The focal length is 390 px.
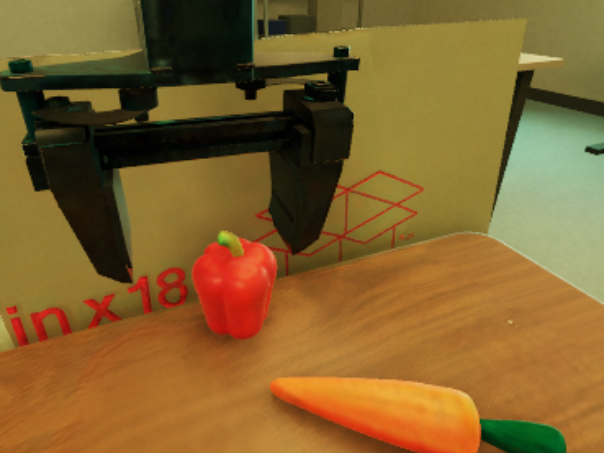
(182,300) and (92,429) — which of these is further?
(182,300)

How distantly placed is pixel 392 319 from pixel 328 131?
0.574ft

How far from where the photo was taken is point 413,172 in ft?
1.03

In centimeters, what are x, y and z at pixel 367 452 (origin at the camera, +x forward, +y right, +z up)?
(18.9, 2.8, -10.1)

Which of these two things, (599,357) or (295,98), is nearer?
(295,98)

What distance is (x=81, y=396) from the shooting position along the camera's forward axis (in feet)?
0.66

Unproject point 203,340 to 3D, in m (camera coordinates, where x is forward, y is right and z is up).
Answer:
(0.236, -0.061, -0.068)

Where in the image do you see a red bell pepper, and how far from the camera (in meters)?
(236, 311), 0.216 meters

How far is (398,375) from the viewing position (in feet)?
0.74

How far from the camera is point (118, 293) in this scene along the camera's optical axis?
24.6cm

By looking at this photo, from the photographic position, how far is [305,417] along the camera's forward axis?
7.89 inches

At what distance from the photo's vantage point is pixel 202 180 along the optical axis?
24.0 cm

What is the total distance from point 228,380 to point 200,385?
15 millimetres

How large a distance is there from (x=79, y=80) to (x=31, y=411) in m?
0.18

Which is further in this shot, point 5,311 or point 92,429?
point 5,311

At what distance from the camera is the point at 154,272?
9.90 inches

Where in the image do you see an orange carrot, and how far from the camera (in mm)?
(457,439), 174 mm

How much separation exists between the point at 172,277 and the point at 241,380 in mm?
85

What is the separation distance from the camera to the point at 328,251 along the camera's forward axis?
30.8 centimetres
